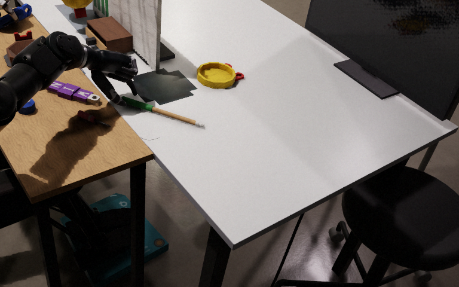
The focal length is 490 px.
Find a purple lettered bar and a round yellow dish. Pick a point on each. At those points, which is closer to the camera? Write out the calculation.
Purple lettered bar: pixel (71, 92), depth ≈ 119.7 cm
Round yellow dish: pixel (205, 74), depth ≈ 136.0 cm
Comparison: 119.7 < 136.0
Answer: purple lettered bar
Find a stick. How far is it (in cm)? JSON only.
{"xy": [189, 121], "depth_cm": 117.9}
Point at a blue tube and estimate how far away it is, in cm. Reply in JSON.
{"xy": [18, 11], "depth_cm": 144.5}
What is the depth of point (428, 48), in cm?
126.3
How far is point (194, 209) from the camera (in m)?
1.99
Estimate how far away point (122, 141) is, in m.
1.11
